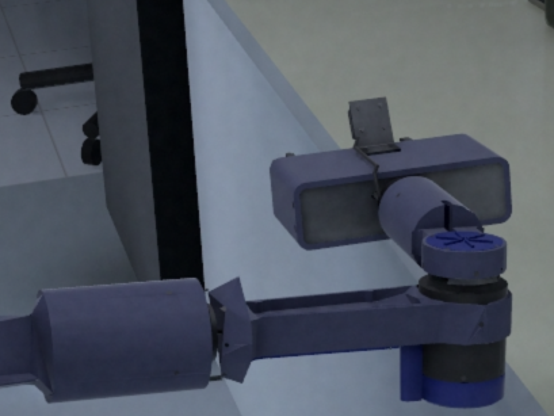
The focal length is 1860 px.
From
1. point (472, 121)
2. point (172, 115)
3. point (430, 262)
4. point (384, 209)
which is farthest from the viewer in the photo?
point (172, 115)

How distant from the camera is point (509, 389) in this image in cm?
150.0

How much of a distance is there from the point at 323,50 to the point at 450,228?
42.43 inches

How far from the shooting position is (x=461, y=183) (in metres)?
1.250

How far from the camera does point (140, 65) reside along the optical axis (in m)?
2.893

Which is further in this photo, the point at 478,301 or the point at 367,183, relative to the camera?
the point at 367,183

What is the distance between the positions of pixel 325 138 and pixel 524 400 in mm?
582

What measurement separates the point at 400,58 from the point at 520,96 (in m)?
0.188

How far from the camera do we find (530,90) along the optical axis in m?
2.053

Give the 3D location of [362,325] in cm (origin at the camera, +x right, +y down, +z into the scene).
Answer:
(5.0, 6.9, 108.7)

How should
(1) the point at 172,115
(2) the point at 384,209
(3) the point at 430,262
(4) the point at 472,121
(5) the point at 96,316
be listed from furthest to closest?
(1) the point at 172,115, (4) the point at 472,121, (2) the point at 384,209, (3) the point at 430,262, (5) the point at 96,316

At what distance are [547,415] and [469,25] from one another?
93.0 cm

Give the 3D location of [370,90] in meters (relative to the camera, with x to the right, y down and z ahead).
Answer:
(0.105, -0.132, 2.080)

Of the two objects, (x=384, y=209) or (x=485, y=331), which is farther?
(x=384, y=209)

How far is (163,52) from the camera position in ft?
9.424

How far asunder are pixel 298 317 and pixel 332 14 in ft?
4.248

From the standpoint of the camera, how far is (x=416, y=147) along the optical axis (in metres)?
1.300

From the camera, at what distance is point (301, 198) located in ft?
4.035

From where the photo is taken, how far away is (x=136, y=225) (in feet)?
10.586

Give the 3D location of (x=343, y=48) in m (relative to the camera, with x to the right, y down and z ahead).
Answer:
(0.079, -0.191, 2.214)

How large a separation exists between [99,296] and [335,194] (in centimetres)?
24.1

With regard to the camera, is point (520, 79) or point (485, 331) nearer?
point (485, 331)

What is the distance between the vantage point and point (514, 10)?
2.310m
